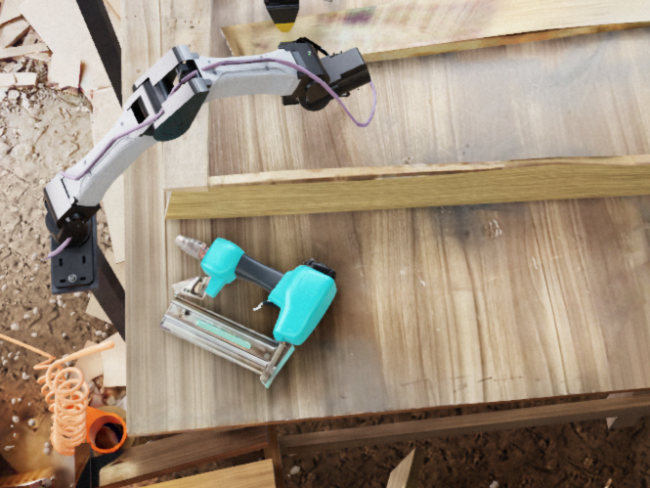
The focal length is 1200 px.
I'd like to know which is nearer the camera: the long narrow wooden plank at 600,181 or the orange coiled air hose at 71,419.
the long narrow wooden plank
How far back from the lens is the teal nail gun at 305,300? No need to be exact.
2.0 metres
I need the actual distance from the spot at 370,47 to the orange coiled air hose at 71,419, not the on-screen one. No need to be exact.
1.0 metres
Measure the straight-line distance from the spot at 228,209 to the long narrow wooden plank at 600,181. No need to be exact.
0.6 metres
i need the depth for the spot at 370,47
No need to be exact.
2.2 metres
